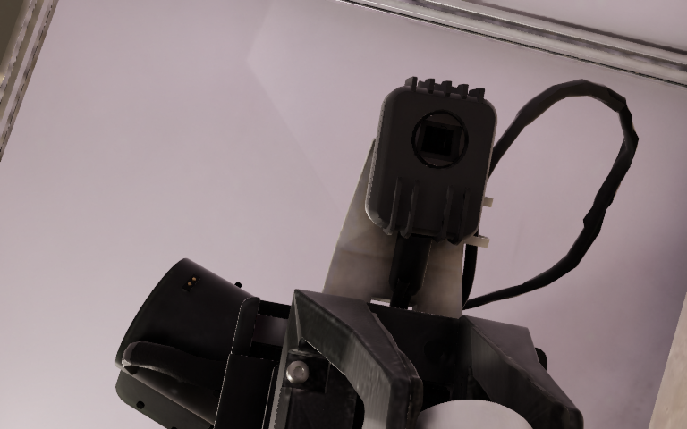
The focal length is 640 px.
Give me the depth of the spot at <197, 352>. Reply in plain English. I'd say 25.9 cm.
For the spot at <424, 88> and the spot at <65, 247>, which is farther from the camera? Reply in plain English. I think the spot at <65, 247>.
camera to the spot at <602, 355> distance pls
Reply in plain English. It's roughly 73.3 cm from the lens.
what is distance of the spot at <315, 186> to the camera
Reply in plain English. It's about 79.8 cm away.
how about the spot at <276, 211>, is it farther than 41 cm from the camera yes
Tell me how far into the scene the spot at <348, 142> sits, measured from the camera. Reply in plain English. That's 79.8 cm.
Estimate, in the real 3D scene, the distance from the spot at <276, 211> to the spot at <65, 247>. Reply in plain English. That's roughly 28.4 cm.
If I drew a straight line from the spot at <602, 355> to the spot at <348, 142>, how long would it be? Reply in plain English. It comes to 39.0 cm.
